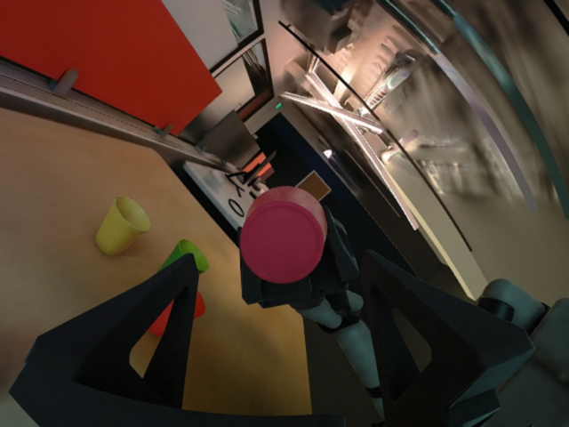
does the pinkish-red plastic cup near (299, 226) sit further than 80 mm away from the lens Yes.
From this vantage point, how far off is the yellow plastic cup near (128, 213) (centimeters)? 42.0
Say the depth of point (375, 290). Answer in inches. 4.1
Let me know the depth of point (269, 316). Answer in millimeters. 785
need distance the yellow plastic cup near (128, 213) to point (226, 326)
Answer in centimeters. 31.1
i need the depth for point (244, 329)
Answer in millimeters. 593
